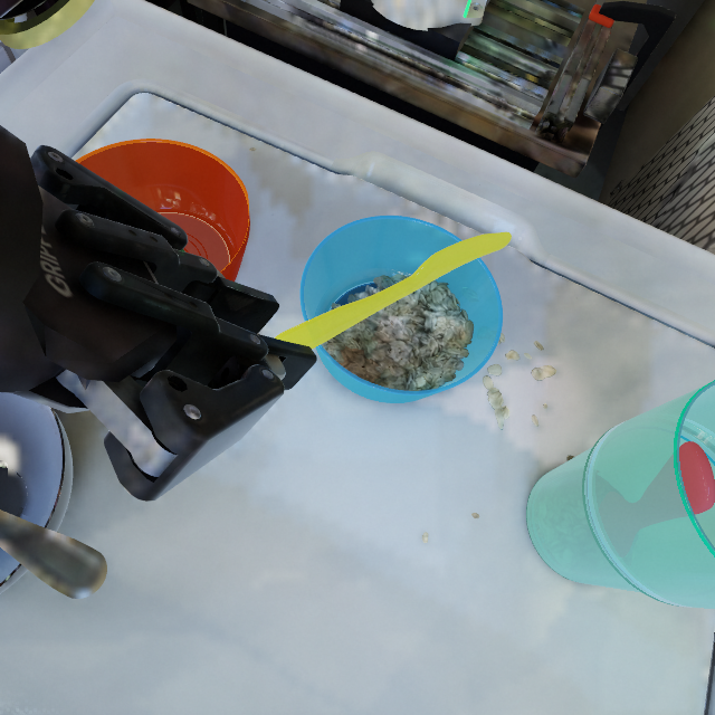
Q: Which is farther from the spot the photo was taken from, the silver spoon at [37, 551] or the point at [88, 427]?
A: the point at [88, 427]
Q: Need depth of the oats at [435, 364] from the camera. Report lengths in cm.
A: 32 centimeters
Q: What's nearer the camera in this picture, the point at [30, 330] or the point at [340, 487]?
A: the point at [30, 330]
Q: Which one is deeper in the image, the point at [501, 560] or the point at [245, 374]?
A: the point at [501, 560]
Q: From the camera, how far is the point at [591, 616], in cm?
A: 30 centimeters
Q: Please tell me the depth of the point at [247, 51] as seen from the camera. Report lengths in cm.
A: 44 centimeters
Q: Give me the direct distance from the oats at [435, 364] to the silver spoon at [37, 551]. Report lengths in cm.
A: 22 centimeters
